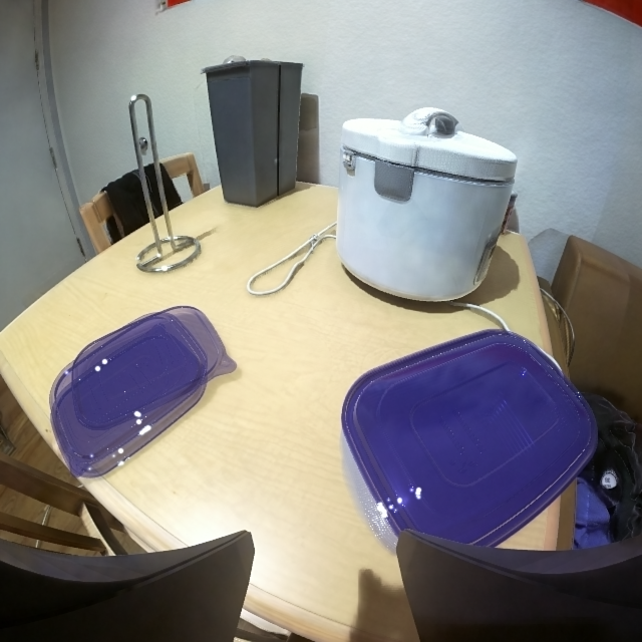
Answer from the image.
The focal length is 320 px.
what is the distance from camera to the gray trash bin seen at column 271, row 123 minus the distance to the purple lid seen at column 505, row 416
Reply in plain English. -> 436 mm behind.
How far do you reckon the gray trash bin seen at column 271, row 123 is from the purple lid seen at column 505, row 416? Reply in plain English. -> About 730 mm apart.
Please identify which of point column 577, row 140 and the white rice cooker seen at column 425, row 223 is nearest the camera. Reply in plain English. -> Going with the white rice cooker seen at column 425, row 223.
